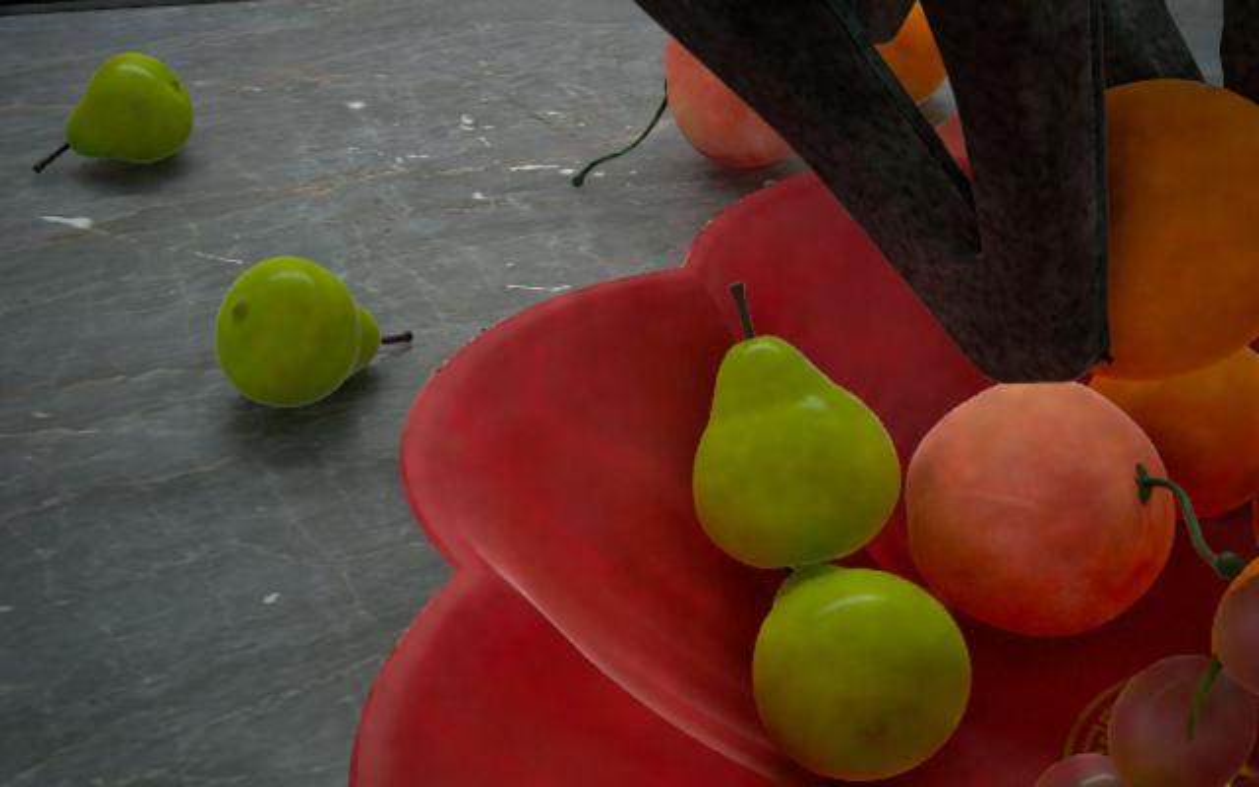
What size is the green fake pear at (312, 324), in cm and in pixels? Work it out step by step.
True size ≈ 3.0 cm
Edge pixels: (256, 401), (343, 283)
Apparent size = sqrt((343 - 256)^2 + (401 - 283)^2) = 147 px
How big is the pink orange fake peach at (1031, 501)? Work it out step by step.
True size ≈ 4.0 cm
Edge pixels: (958, 405), (1117, 614)
Apparent size = sqrt((1117 - 958)^2 + (614 - 405)^2) = 263 px
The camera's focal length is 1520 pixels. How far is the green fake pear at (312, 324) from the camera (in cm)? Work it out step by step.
Distance = focal length * true size / apparent size = 1520 * 3.0 / 147 = 31.0 cm
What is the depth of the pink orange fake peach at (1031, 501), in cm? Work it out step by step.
Distance = focal length * true size / apparent size = 1520 * 4.0 / 263 = 23.1 cm
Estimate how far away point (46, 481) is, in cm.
30.1
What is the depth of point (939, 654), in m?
0.21
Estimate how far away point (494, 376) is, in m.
0.23
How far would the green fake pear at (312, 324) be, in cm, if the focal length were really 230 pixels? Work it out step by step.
Distance = focal length * true size / apparent size = 230 * 3.0 / 147 = 4.7 cm
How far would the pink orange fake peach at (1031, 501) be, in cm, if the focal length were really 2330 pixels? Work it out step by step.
Distance = focal length * true size / apparent size = 2330 * 4.0 / 263 = 35.4 cm
